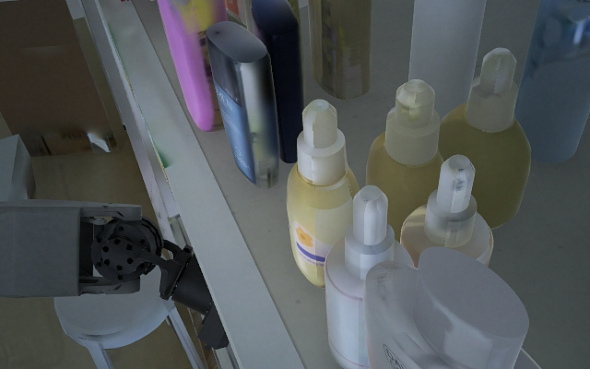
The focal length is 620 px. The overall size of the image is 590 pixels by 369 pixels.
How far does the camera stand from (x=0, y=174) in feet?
6.724

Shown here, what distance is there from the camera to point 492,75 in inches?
12.68

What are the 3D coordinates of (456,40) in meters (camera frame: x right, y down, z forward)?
(0.104, -0.093, 0.400)

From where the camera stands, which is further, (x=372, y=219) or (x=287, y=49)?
(x=287, y=49)

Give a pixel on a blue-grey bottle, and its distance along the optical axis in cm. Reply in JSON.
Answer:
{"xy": [240, 100], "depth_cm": 36.8}

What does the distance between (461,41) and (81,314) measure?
132.9 centimetres

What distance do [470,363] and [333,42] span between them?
0.961 feet

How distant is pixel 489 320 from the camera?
0.632 feet

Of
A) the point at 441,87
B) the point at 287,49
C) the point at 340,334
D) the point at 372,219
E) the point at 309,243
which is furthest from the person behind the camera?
the point at 441,87

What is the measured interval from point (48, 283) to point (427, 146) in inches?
17.65

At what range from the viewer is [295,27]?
36.5 cm

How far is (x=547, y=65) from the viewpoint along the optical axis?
376mm

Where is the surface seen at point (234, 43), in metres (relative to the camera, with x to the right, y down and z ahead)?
(-0.035, -0.081, 0.357)

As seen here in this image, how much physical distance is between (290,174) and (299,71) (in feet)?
0.243

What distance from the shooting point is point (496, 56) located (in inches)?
12.54

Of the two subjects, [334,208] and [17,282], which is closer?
[334,208]

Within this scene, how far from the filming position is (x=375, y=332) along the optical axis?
0.247m

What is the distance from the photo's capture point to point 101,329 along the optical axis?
1467 mm
